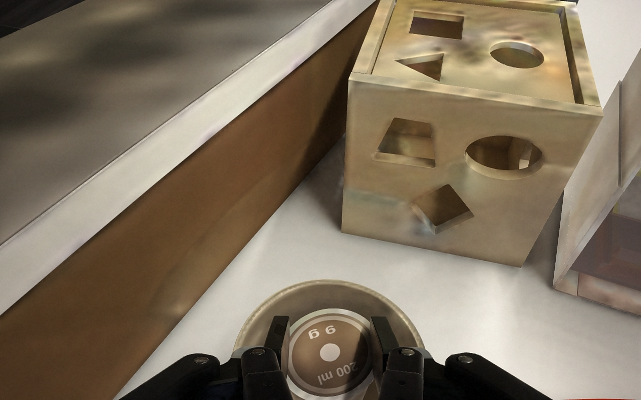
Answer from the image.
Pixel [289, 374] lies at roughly 0.195m from the camera.
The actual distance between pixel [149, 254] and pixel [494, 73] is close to 0.232m.
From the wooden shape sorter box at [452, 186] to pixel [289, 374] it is 0.173m.
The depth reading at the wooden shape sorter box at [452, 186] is 0.307m.
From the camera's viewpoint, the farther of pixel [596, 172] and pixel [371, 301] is pixel [596, 172].
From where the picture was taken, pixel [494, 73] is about 0.281m away.
